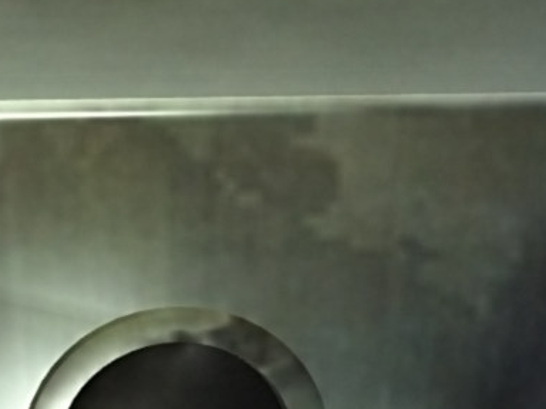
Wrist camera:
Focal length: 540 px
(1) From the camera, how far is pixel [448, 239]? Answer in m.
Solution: Roughly 0.193 meters.
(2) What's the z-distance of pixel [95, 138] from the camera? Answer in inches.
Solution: The depth is 6.0 inches.
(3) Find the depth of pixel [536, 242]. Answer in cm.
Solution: It's 20.3 centimeters away.
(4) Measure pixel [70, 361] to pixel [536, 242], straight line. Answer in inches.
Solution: Best guess: 6.0 inches.
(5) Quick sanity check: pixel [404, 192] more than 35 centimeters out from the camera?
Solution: no
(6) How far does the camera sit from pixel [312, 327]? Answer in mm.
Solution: 183 millimeters from the camera.
